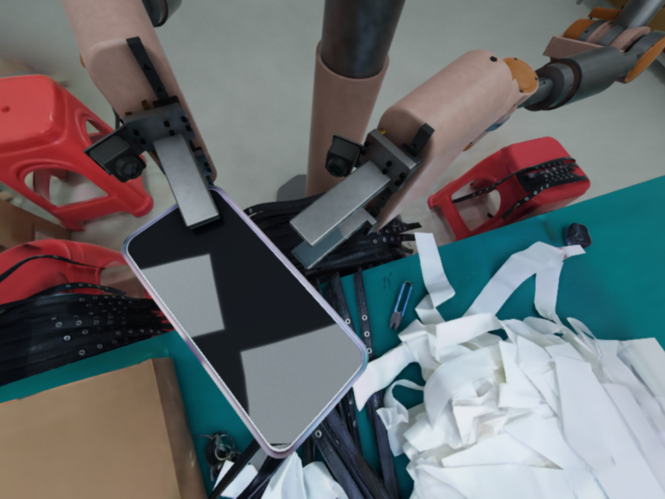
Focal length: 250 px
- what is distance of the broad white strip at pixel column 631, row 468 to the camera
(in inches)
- about 14.2 inches
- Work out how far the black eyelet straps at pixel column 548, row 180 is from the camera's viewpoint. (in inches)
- about 38.8 inches
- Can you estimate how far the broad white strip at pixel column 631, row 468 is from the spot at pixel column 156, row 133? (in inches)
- about 26.5 inches
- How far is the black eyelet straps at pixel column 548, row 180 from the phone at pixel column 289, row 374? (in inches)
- about 48.2 inches
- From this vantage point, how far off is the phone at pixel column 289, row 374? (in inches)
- about 5.7 inches
